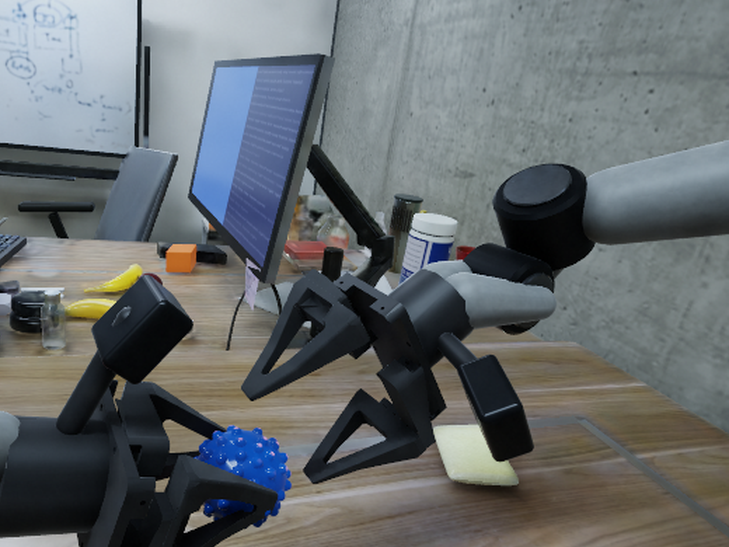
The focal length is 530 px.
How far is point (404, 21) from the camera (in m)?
1.821
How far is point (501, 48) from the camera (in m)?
1.337
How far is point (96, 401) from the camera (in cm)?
26.3
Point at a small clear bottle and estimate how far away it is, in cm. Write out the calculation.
Location: (53, 335)
Edges: (51, 290), (54, 348)
Size in pixels = √((54 − 51)² + (348 − 290)²) = 58 px
Actual size ≈ 9.6 cm
Distance = focal length × actual size / size in pixels = 530 × 9.6 / 58 = 87.7 cm
